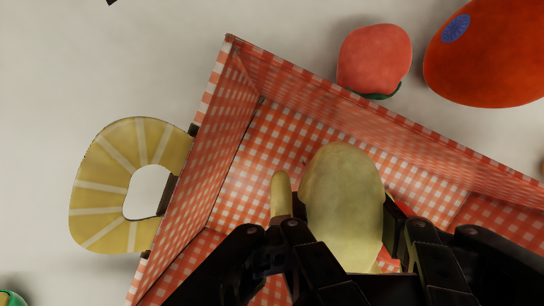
The red strawberry plush at pixel <386, 46> lies roughly 0.111 m from the fingertips.
